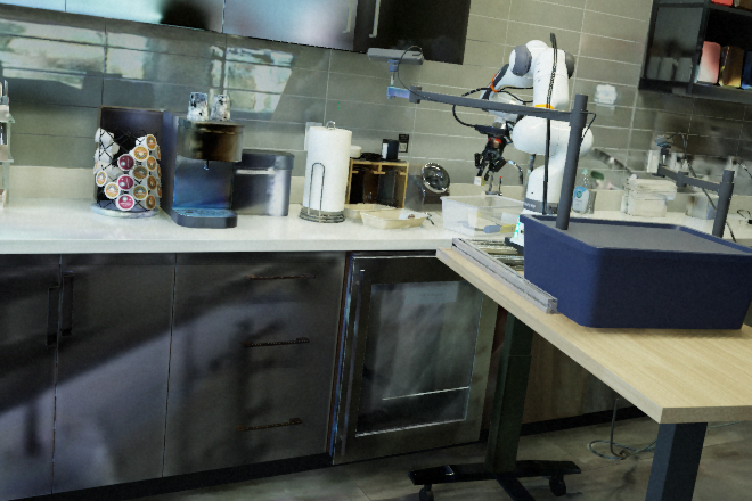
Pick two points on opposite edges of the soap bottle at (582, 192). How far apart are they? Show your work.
Actual size ≈ 20.7 cm
Edge pixels: (579, 212), (586, 168)
Size in the image = √((586 - 579)² + (212 - 168)²) = 45 px
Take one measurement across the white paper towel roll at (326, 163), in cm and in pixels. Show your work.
Actual size ≈ 28.8 cm
Edge pixels: (323, 210), (330, 127)
Size in the image = √((330 - 323)² + (210 - 127)²) = 83 px
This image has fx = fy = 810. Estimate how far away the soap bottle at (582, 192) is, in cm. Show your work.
Depth = focal length · actual size / size in the image = 810 · 20.7 / 45 = 372.6 cm
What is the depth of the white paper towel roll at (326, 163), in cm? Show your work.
Depth = focal length · actual size / size in the image = 810 · 28.8 / 83 = 281.1 cm
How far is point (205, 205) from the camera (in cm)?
261.1
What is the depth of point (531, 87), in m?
2.880
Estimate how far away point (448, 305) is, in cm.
283.9
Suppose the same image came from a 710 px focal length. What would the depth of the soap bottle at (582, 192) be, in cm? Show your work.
Depth = focal length · actual size / size in the image = 710 · 20.7 / 45 = 326.6 cm
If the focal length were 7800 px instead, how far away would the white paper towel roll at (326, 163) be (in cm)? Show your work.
Depth = focal length · actual size / size in the image = 7800 · 28.8 / 83 = 2706.5 cm
